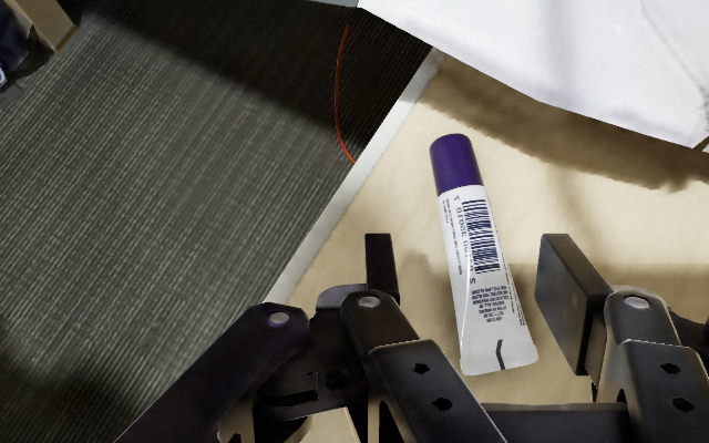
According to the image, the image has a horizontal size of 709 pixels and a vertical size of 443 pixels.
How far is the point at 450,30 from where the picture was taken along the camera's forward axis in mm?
155

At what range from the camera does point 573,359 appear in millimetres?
141

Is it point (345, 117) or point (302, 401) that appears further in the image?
point (345, 117)

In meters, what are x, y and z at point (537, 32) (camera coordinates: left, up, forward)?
(-0.047, 0.049, 0.153)

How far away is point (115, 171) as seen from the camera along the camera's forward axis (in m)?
0.985

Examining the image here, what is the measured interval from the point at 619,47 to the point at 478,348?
101 mm

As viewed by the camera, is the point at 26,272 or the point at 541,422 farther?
the point at 26,272

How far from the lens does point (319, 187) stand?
0.967 meters

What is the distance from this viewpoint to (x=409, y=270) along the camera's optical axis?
0.214 meters

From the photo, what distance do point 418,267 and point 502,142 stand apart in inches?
2.37

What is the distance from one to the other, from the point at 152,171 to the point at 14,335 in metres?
0.324

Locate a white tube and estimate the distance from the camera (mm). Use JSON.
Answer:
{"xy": [494, 323], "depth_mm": 198}

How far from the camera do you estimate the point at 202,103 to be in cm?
102.1

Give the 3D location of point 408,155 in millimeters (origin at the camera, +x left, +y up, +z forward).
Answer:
(-21, 25, 229)

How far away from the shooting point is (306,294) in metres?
0.212

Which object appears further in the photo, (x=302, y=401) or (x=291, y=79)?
(x=291, y=79)

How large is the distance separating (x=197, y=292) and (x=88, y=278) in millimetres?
176

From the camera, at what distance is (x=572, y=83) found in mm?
155
